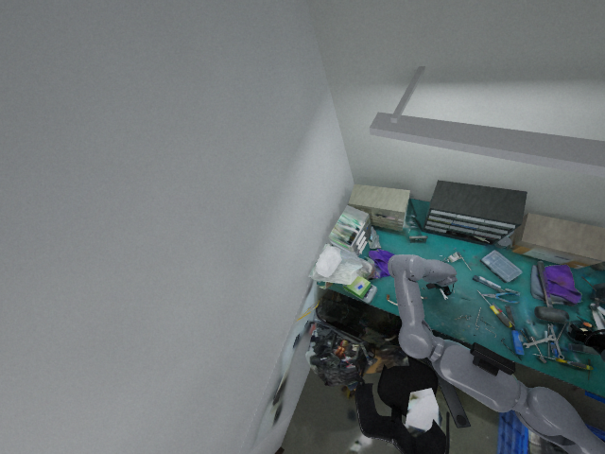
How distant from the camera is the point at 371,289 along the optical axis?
1.394m

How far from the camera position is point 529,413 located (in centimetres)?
70.0

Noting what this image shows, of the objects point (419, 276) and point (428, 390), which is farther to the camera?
point (428, 390)

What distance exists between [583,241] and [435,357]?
0.927 m

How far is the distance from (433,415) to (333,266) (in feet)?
3.603

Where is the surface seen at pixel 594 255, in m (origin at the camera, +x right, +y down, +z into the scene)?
(1.332, 0.134, 0.996)

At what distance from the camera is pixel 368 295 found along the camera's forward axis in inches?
54.73

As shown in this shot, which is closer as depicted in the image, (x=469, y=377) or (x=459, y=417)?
(x=469, y=377)

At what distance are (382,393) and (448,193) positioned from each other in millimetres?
1334

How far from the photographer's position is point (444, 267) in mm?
995

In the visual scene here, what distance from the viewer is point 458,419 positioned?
1535 mm

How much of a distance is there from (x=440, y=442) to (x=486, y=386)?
0.755 m

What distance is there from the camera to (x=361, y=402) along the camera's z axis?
4.309ft

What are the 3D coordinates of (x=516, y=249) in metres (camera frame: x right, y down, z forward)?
(1.186, 0.125, 1.199)

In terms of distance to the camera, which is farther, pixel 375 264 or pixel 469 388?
pixel 375 264

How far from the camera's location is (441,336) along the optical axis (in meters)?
1.720

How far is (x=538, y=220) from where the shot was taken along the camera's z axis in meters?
1.114

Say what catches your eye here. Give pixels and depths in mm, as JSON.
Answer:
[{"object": "clear lidded parts box", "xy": [504, 268], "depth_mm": 1191}, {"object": "black chair", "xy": [380, 428], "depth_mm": 1232}, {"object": "grey cloth", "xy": [539, 292], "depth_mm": 1130}, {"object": "cardboard box", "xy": [530, 236], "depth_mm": 1102}, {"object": "streaked storage box", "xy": [346, 232], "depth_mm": 1298}, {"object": "purple cloth", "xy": [561, 272], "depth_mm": 1110}]
